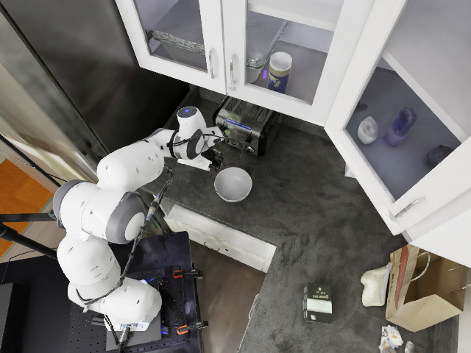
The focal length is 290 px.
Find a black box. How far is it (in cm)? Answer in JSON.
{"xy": [321, 310], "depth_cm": 101.1}
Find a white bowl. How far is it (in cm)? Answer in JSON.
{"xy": [238, 183], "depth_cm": 136.0}
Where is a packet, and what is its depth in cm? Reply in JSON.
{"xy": [394, 332], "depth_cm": 103.6}
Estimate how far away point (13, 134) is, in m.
1.05
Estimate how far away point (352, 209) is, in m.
1.29
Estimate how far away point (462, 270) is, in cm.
86.6
